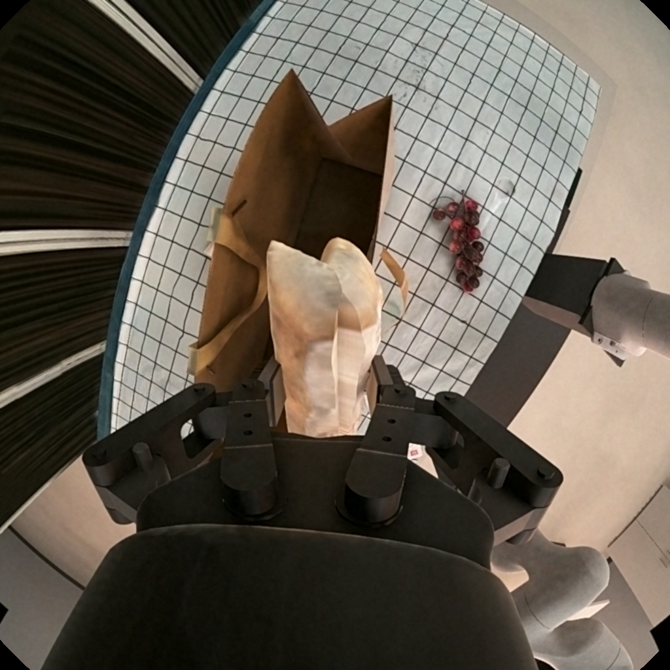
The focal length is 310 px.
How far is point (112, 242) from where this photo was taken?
703mm

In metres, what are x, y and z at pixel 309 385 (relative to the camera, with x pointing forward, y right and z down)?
(0.130, -0.011, 0.021)

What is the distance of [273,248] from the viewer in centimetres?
12.4

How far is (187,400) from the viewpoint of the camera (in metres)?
0.10

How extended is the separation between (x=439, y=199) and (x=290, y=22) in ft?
1.47

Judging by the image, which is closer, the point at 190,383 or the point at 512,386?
the point at 190,383

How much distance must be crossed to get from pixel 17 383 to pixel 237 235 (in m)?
0.84

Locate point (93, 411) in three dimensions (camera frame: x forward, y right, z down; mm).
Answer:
(1014, -1019, 321)

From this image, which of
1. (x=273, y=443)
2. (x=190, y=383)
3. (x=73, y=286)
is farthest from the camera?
(x=73, y=286)

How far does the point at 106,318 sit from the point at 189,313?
631 mm

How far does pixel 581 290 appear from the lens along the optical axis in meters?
0.52

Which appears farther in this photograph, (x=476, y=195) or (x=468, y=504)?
(x=476, y=195)

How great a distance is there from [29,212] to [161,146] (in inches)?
16.85

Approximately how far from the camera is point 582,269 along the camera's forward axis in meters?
0.54

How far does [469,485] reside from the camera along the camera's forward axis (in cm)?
8.7

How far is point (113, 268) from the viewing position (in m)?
0.78

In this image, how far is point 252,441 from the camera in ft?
0.24
